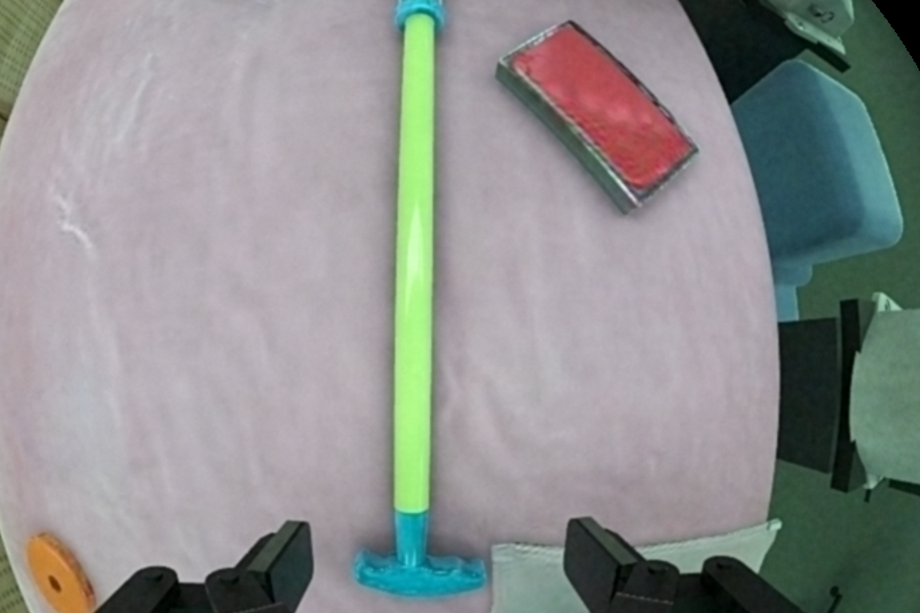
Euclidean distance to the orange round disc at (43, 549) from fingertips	34.9 cm
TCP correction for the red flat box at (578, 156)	8.7 cm right / 18.2 cm up
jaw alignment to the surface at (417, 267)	0.8 cm left / 10.6 cm up
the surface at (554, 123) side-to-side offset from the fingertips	7.2 cm right
